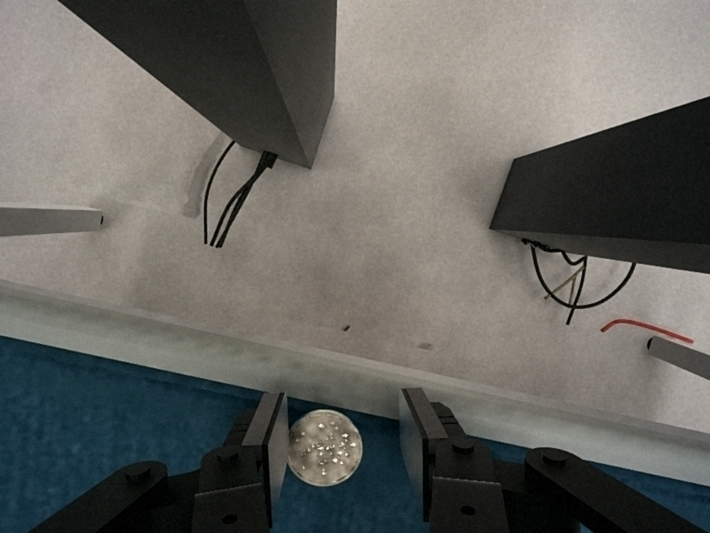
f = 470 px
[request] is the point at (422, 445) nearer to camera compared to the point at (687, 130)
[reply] yes
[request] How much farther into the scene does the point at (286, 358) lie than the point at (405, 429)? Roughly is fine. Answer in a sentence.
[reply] My estimate is 0.02m.
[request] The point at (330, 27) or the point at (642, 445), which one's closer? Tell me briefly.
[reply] The point at (642, 445), I think.
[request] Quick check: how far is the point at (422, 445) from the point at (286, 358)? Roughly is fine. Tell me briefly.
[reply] About 0.06m, straight-line.
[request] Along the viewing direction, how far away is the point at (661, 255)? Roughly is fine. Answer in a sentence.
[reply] The point at (661, 255) sits about 0.53m away.
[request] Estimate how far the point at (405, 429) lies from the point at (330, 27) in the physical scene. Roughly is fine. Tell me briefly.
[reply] About 0.47m, straight-line.
